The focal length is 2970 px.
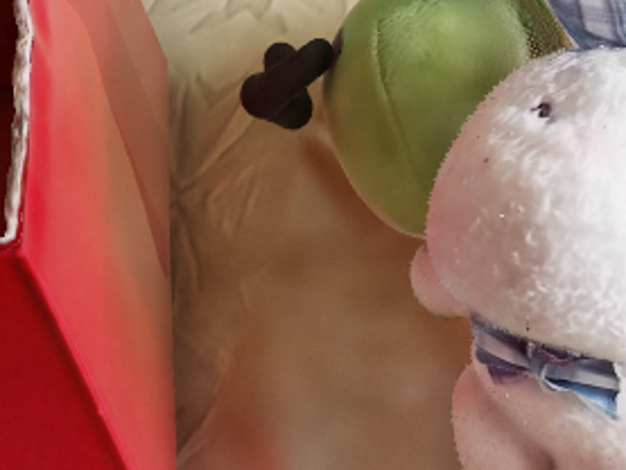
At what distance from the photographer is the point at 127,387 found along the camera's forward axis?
2.325ft

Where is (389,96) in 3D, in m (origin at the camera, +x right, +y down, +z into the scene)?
(0.018, -0.032, 0.694)

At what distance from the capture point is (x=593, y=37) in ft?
2.17

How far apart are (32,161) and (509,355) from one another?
0.381 ft

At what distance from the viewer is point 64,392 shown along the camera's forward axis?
676 mm

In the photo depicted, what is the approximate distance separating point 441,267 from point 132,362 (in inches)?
3.70

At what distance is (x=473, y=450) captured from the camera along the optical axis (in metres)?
0.71

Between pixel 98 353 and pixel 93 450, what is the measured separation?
0.02 meters

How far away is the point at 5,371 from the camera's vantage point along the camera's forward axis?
669 millimetres

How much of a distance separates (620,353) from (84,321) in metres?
0.12

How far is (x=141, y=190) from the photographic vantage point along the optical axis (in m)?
0.78

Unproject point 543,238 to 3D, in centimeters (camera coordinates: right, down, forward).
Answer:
(4.9, 0.1, 63.7)

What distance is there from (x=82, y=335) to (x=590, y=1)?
0.14 metres

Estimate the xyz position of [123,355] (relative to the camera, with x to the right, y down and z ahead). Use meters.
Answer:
(-0.045, 0.029, 0.710)

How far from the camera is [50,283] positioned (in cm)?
65.7

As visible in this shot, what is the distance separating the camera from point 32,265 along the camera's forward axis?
0.65 meters

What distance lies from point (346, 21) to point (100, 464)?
0.12 m

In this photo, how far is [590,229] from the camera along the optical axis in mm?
634
